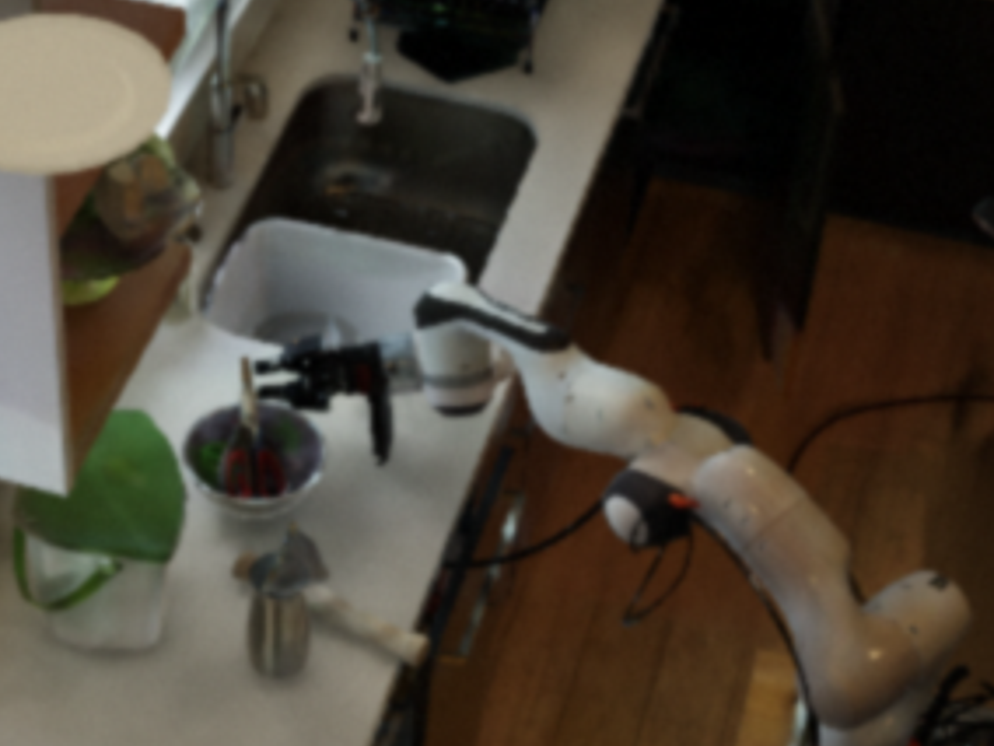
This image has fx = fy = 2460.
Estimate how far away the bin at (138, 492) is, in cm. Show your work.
Physical span ≈ 20.9 cm
Opposite edges: (14, 528), (181, 528)
Span in the image = 181 − 14 = 167 px
Depth = focal length × physical span / span in the image = 2460 × 20.9 / 167 = 307.9 cm
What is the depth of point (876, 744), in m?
2.98
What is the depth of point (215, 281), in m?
3.77
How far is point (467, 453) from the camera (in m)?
3.48
